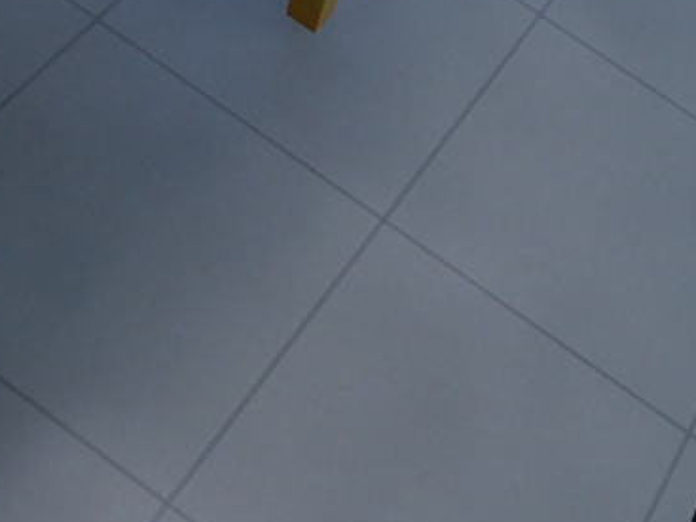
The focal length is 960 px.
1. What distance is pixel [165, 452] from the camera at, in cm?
92.8 cm
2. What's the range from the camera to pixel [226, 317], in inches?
39.5 in
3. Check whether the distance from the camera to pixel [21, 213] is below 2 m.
yes
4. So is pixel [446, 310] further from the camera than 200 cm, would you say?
no
